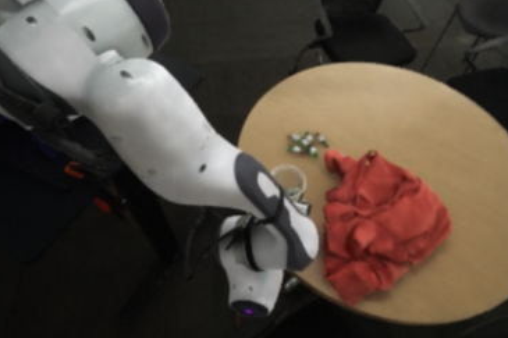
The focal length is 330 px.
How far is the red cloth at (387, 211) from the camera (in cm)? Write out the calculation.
Physical size ≈ 33.0 cm
Edges: (385, 290), (389, 161)
Size in the image = sqrt((389 - 385)^2 + (290 - 161)^2) = 129 px
Depth = focal length * physical size / size in the image = 330 * 33.0 / 129 = 84.4 cm
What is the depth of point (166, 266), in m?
1.44
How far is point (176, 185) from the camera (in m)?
0.39
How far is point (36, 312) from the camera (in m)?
1.36
